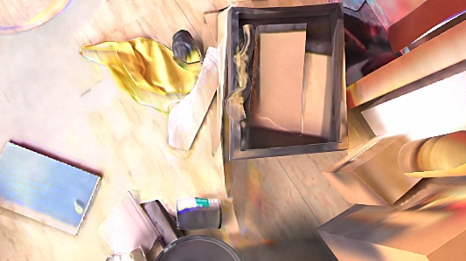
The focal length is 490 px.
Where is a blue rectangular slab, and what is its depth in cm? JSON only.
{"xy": [26, 188], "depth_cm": 144.0}
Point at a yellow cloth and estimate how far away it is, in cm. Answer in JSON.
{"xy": [136, 54], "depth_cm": 150.6}
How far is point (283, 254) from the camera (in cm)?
151.9
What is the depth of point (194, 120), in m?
1.501
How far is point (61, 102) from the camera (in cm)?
149.5
